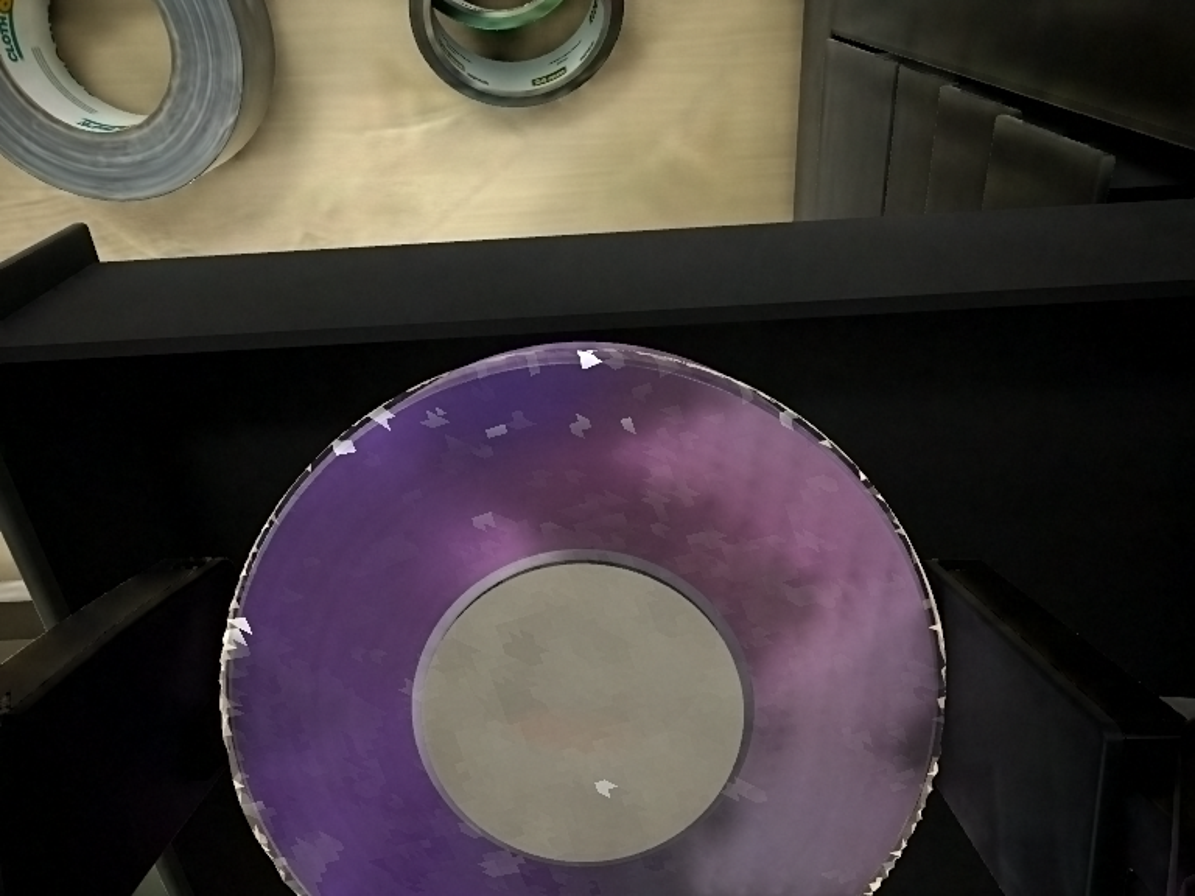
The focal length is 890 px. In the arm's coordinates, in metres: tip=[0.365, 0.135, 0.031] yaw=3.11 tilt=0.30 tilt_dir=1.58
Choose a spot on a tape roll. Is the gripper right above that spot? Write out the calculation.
Tape roll: at (537, 86)
Going straight down, the gripper lands at: (584, 362)
Error right in the image: about -0.022 m
Error up in the image: about 0.014 m
Image right, in the arm's axes = (cos(yaw), sin(yaw)) = (cos(3.11), sin(3.11)) = (-1.000, 0.032)
Image up, in the arm's axes = (-sin(yaw), cos(yaw)) = (-0.032, -1.000)
Move = error right * image right + error up * image up = -0.022 * (-1.000, 0.032) + 0.014 * (-0.032, -1.000) = (0.022, -0.015) m
Target = tip + move = (0.365, 0.135) + (0.022, -0.015) = (0.387, 0.120) m
Distance to move = sqrt(0.022^2 + (-0.015)^2) = 0.027 m
Lined up (within 0.02 m)? 0.027 >= 0.02, so no
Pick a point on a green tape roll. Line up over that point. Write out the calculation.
Green tape roll: at (466, 11)
Going straight down, the gripper lands at: (584, 362)
Error right in the image: about -0.054 m
Error up in the image: about 0.046 m
Image right, in the arm's axes = (cos(yaw), sin(yaw)) = (cos(3.11), sin(3.11)) = (-1.000, 0.032)
Image up, in the arm's axes = (-sin(yaw), cos(yaw)) = (-0.032, -1.000)
Move = error right * image right + error up * image up = -0.054 * (-1.000, 0.032) + 0.046 * (-0.032, -1.000) = (0.053, -0.048) m
Target = tip + move = (0.365, 0.135) + (0.053, -0.048) = (0.418, 0.087) m
Distance to move = sqrt(0.053^2 + (-0.048)^2) = 0.072 m
Lined up before moving (within 0.02 m)? 0.072 >= 0.02, so no
